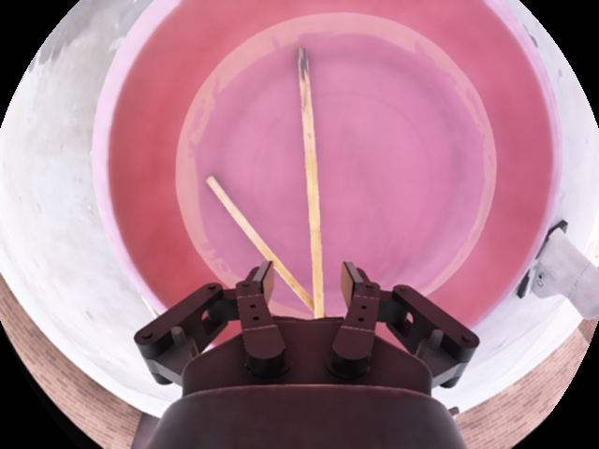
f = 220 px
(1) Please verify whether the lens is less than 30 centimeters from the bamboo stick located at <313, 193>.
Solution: Yes.
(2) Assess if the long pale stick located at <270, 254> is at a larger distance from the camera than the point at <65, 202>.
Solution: No.
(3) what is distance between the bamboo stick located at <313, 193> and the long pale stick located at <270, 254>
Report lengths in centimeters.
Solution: 9
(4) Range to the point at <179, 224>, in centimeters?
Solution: 23
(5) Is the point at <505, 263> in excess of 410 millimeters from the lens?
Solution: No.
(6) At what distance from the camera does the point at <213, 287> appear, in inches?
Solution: 4
